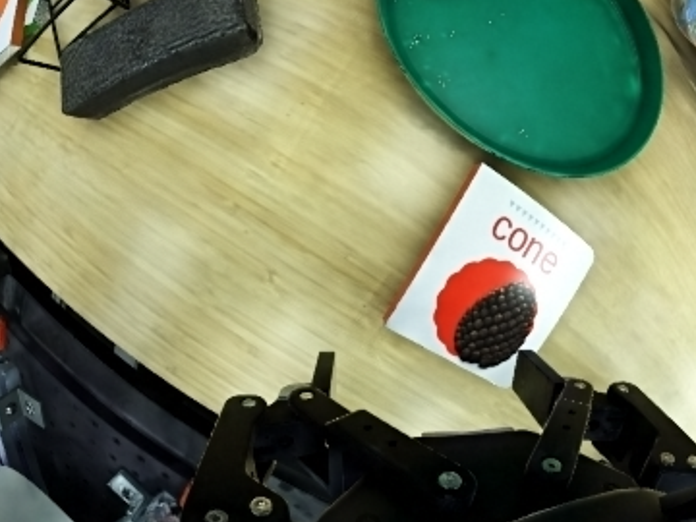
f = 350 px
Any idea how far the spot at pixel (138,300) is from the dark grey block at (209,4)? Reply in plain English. The distance from the spot at pixel (138,300) to the dark grey block at (209,4) is 17.9cm.
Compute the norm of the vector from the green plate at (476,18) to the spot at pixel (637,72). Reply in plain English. The straight-line distance between the green plate at (476,18) and the spot at pixel (637,72) is 11.8cm.
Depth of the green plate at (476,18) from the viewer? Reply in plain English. The green plate at (476,18) sits 15.7cm from the camera.
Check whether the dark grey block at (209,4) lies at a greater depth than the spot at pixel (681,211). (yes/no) no
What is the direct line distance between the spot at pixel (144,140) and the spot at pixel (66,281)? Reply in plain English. distance from the spot at pixel (144,140) to the spot at pixel (66,281) is roughly 11.9cm
